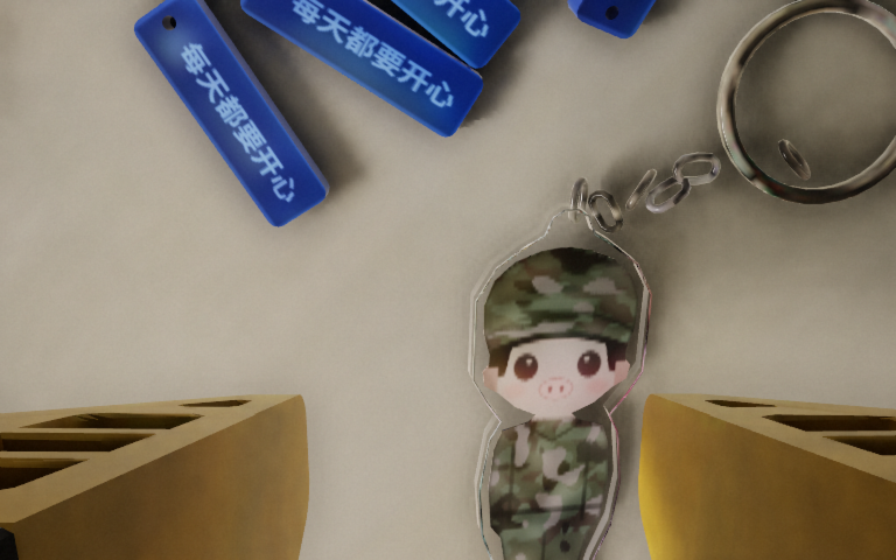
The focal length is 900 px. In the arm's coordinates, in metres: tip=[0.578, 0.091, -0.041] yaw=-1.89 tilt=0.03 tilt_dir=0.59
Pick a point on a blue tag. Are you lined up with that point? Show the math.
Blue tag: at (284, 197)
Where the gripper would land: (470, 375)
Gap right in the image ≈ -0.023 m
Gap up in the image ≈ 0.023 m
Image right, in the arm's axes = (cos(yaw), sin(yaw)) = (cos(-1.89), sin(-1.89)) = (-0.314, -0.949)
Image up, in the arm's axes = (-sin(yaw), cos(yaw)) = (0.949, -0.314)
Move = gap right · image right + gap up · image up = -0.023 · (-0.314, -0.949) + 0.023 · (0.949, -0.314) = (0.029, 0.015) m
Target = tip + move = (0.578, 0.091) + (0.029, 0.015) = (0.607, 0.106) m
Length of the move = √(0.029² + 0.015²) = 0.033 m
Lined up (within 0.02 m)? 0.033 ≥ 0.02, so no
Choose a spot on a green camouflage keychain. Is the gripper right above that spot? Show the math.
Green camouflage keychain: at (536, 481)
Where the gripper would land: (470, 375)
Gap right in the image ≈ 0.010 m
Gap up in the image ≈ -0.017 m
Image right, in the arm's axes = (cos(yaw), sin(yaw)) = (cos(-1.89), sin(-1.89)) = (-0.314, -0.949)
Image up, in the arm's axes = (-sin(yaw), cos(yaw)) = (0.949, -0.314)
Move = gap right · image right + gap up · image up = 0.010 · (-0.314, -0.949) + (-0.017) · (0.949, -0.314) = (-0.019, -0.004) m
Target = tip + move = (0.578, 0.091) + (-0.019, -0.004) = (0.559, 0.087) m
Length of the move = √((-0.019)² + (-0.004)²) = 0.019 m
Lined up (within 0.02 m)? 0.019 < 0.02, so yes
